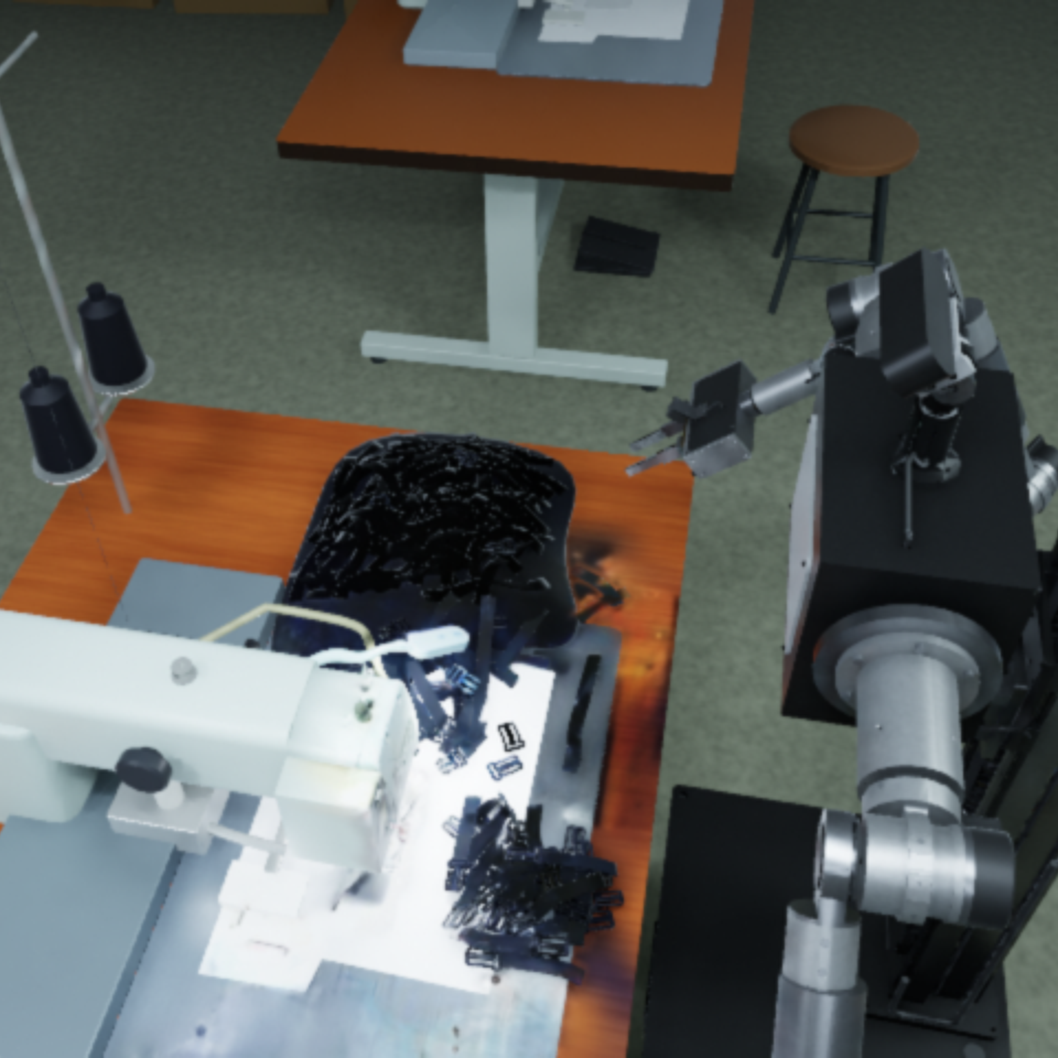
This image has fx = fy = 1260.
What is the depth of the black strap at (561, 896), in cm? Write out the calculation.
True size ≈ 13.2 cm
Edge pixels: (507, 929), (601, 874)
Size in the image = √((601 − 507)² + (929 − 874)²) = 109 px
Distance from the camera = focal length × true size ÷ size in the image = 1260 × 13.2 ÷ 109 = 152.6 cm
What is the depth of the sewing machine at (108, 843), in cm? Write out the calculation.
True size ≈ 44.5 cm
Edge pixels: (102, 626), (114, 1022)
Size in the image = √((114 − 102)² + (1022 − 626)²) = 396 px
Distance from the camera = focal length × true size ÷ size in the image = 1260 × 44.5 ÷ 396 = 141.6 cm
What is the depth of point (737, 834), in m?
2.004
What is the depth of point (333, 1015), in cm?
141.1
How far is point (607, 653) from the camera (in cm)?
173.8
